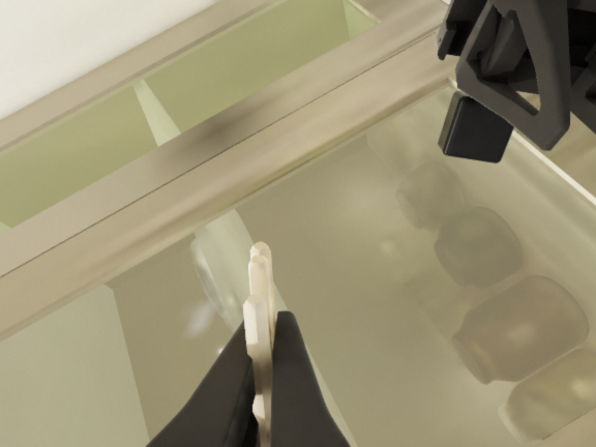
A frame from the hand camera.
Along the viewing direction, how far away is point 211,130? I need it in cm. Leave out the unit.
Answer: 66.9
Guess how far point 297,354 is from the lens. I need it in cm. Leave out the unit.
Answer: 7.2
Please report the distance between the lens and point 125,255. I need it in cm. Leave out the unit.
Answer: 58.8
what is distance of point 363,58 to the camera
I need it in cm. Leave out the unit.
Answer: 66.4
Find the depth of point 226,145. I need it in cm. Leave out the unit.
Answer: 64.5
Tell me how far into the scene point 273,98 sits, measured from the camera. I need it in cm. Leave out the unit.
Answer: 67.0
